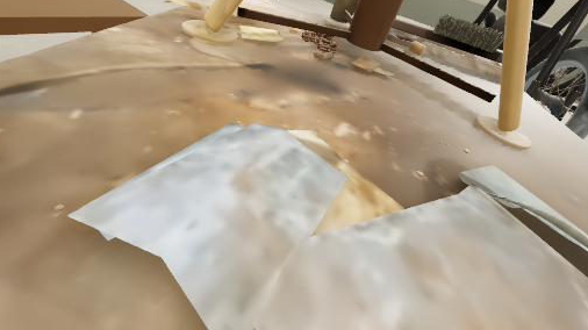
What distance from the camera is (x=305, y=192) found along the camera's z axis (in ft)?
0.261

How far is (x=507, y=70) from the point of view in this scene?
0.159 meters

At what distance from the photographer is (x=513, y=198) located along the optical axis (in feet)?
0.378

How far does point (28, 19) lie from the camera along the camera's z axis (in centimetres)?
46.6

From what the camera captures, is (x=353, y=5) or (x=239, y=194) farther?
(x=353, y=5)

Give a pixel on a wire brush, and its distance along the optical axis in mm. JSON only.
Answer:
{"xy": [483, 42], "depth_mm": 311}

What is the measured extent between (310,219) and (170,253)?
3.8 centimetres

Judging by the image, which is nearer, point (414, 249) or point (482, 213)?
point (414, 249)

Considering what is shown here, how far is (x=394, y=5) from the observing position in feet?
0.649

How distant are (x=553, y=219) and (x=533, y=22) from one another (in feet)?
5.677

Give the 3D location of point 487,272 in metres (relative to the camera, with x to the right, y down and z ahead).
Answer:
(0.061, 0.034, 0.073)

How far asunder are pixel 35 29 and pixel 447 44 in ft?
2.474

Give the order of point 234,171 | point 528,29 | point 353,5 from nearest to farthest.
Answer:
point 234,171
point 528,29
point 353,5

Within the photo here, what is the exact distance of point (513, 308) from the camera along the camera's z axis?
6.6 cm

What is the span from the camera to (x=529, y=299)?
0.069 metres

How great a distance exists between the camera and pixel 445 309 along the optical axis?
61 millimetres

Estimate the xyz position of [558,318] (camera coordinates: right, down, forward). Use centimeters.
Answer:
(7.7, 4.5, 6.7)
